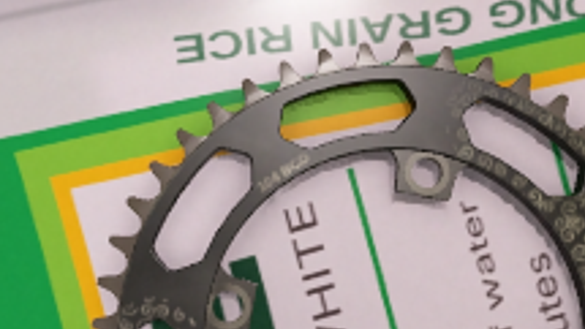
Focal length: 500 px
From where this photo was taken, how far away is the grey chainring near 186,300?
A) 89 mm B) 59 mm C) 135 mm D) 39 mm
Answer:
C
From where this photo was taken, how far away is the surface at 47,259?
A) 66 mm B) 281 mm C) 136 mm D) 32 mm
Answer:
C
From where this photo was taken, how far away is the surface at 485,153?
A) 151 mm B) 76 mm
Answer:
A
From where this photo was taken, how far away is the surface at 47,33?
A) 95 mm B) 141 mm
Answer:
B
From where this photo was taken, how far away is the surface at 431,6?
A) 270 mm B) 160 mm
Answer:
B
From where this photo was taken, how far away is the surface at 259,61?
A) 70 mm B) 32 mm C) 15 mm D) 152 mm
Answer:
D
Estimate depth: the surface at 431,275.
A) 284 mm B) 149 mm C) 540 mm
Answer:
B
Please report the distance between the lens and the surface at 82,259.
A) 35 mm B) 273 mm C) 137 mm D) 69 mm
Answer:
C
